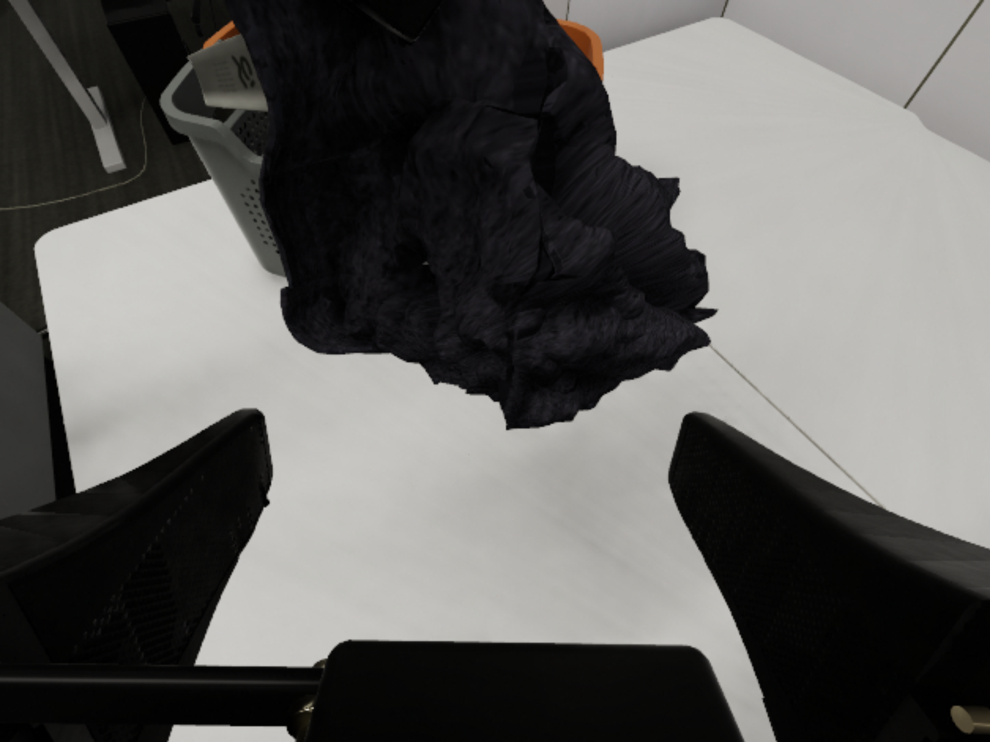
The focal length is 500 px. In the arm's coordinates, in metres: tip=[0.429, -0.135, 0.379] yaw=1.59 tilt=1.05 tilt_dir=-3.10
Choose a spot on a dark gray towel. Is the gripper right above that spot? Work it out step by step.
Dark gray towel: pixel (446, 166)
Going straight down, the gripper lands at: (477, 617)
Error right in the picture ~ -0.010 m
Error up in the picture ~ 0.081 m
Picture right, in the arm's axes = (cos(yaw), sin(yaw)) = (cos(1.59), sin(1.59)) = (-0.019, 1.000)
Picture up, in the arm's axes = (-sin(yaw), cos(yaw)) = (-1.000, -0.019)
Move = error right * picture right + error up * picture up = -0.010 * (-0.019, 1.000) + 0.081 * (-1.000, -0.019) = (-0.081, -0.012) m
Target = tip + move = (0.429, -0.135) + (-0.081, -0.012) = (0.348, -0.147) m
Distance to move = sqrt((-0.081)**2 + (-0.012)**2) = 0.082 m
Lined up (within 0.02 m)? 0.082 >= 0.02, so no
